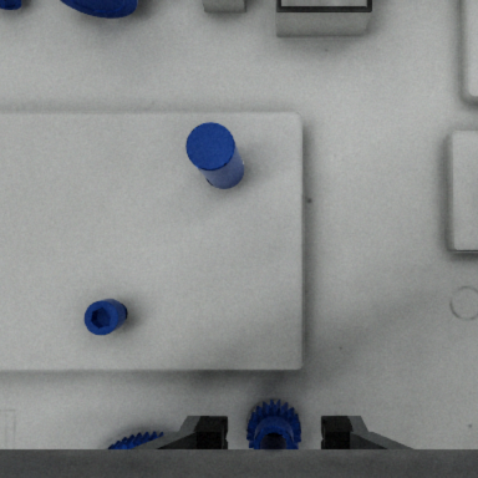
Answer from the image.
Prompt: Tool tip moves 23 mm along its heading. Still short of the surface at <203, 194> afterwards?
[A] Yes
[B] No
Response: B

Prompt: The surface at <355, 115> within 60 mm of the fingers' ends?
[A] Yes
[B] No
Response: B

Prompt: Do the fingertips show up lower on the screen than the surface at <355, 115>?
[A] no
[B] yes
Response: B

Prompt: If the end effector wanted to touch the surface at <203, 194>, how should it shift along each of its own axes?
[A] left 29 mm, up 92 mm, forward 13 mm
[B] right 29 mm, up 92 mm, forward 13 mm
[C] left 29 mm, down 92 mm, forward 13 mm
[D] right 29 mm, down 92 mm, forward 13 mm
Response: A

